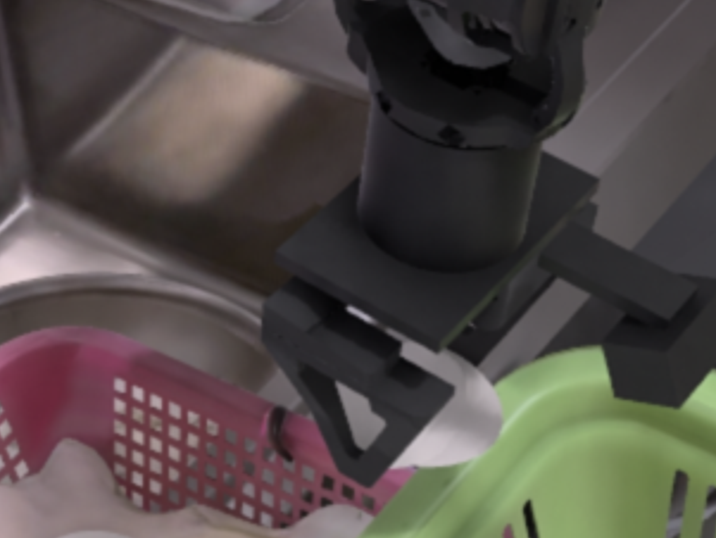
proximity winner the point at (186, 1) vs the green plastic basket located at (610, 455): the green plastic basket located at (610, 455)
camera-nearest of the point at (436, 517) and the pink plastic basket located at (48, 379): the point at (436, 517)
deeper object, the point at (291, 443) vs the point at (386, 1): the point at (291, 443)
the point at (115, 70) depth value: 166.9 cm
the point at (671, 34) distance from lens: 156.8 cm
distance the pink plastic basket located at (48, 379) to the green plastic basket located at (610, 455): 30.2 cm
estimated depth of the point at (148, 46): 163.1 cm
